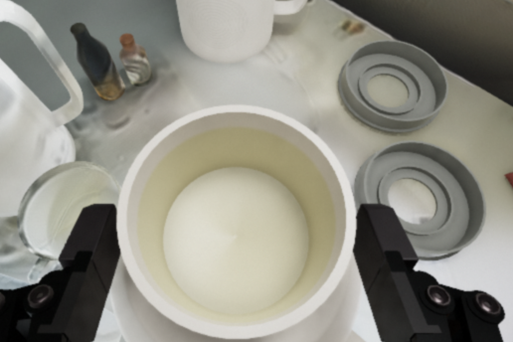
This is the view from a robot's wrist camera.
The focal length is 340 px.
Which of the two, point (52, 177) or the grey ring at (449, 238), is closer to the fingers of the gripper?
Point (52, 177).
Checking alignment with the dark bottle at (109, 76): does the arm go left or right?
Left.
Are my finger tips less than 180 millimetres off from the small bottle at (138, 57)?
Nope.
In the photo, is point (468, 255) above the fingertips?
Nope.
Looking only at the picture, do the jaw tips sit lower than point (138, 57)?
Yep.
